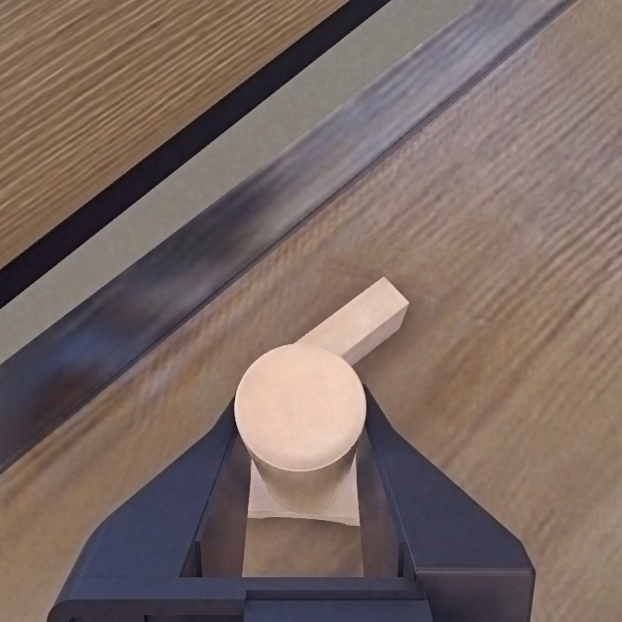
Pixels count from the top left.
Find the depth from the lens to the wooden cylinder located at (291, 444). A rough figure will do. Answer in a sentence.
The wooden cylinder located at (291, 444) is at a depth of 14 cm.
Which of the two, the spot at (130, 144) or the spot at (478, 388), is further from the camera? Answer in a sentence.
As for the spot at (130, 144) and the spot at (478, 388), the farther away is the spot at (478, 388).
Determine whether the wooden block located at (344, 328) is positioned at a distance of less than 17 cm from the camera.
no
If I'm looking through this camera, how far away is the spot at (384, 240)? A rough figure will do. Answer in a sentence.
Along the camera's viewing axis, the spot at (384, 240) is 30 cm out.
